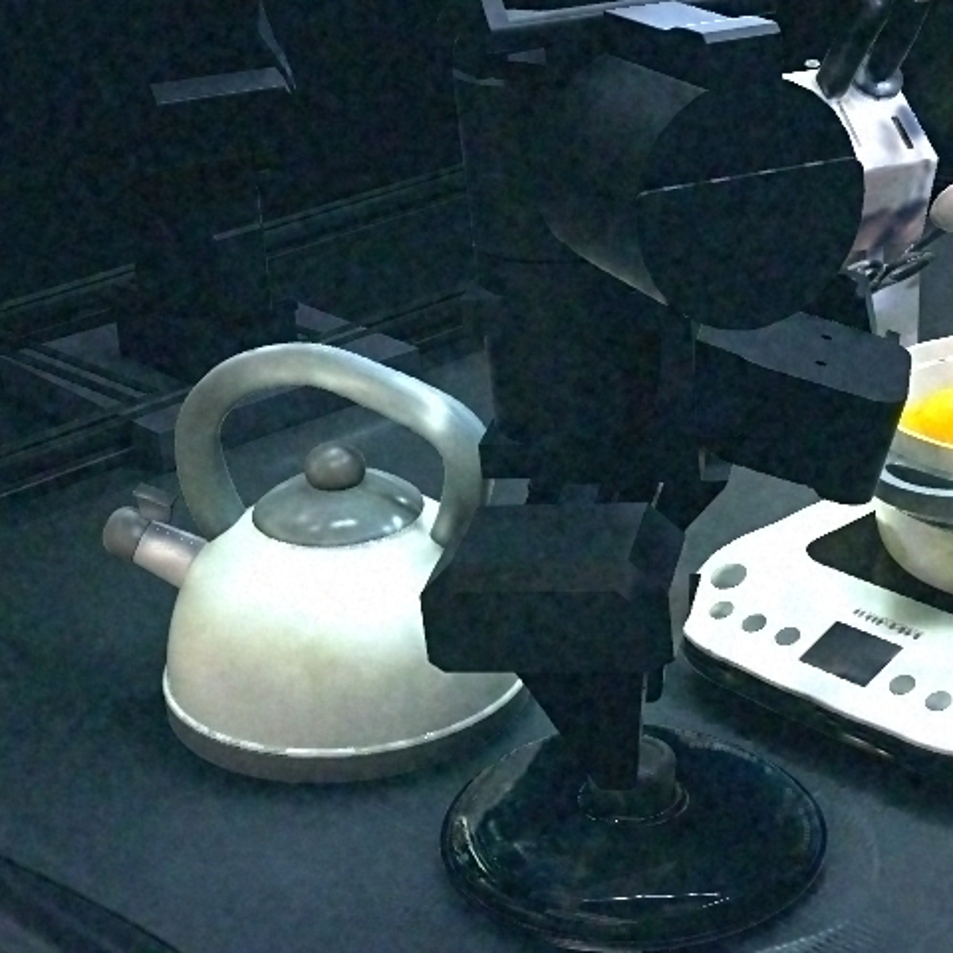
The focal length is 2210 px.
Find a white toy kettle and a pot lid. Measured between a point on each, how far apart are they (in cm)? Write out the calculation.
White toy kettle: pixel (324, 656), depth ≈ 69.2 cm
Pot lid: pixel (560, 844), depth ≈ 63.6 cm
Gap in the image plane ≈ 8.9 cm
Depth gap = 69.2 - 63.6 = 5.6 cm
Total distance = √(gap in the image plane² + depth gap²) = √(8.9² + 5.6²) = 10.5 cm
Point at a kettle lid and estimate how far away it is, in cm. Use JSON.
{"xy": [346, 497], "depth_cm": 71.5}
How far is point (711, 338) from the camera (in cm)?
57.5
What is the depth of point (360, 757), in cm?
69.7
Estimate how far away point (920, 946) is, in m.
0.610
